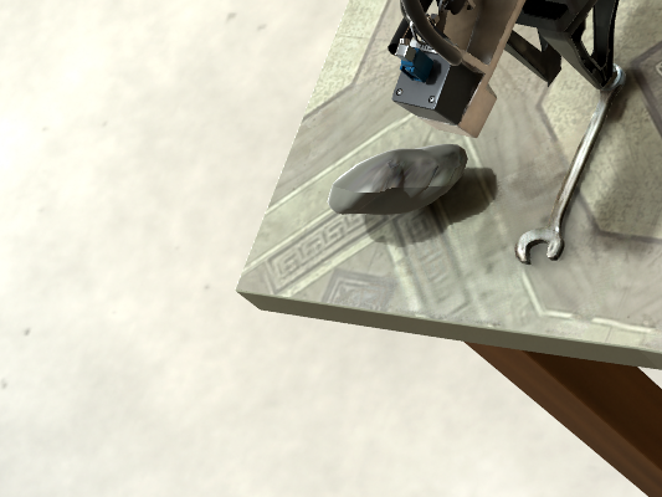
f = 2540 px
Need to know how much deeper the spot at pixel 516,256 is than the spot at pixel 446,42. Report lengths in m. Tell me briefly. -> The spot at pixel 516,256 is 0.20 m farther back.
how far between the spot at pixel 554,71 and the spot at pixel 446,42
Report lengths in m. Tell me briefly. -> 0.19 m or so.
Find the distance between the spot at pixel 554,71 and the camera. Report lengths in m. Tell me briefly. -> The camera is 1.41 m from the spot at pixel 554,71.
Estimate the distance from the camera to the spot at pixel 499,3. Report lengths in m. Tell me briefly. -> It's about 1.31 m away.
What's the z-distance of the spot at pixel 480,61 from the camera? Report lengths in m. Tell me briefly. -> It's about 1.30 m away.
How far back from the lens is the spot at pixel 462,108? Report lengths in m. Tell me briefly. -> About 1.31 m from the camera.
